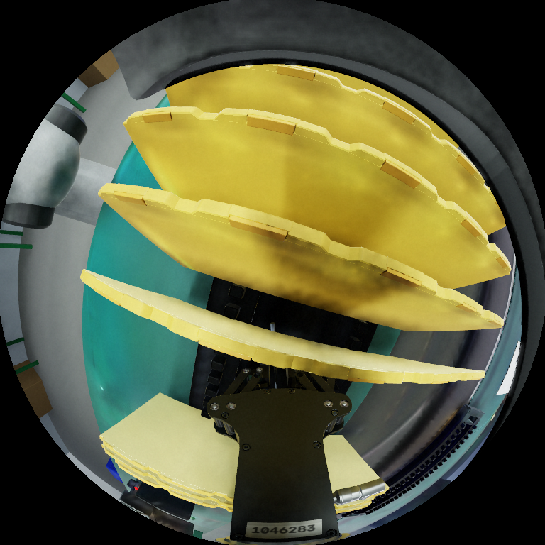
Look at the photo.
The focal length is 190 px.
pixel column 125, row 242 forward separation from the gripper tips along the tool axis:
0.039 metres.
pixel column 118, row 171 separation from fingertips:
0.296 metres.
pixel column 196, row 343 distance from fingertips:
0.084 metres.
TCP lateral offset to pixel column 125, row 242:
Left: 0.172 metres.
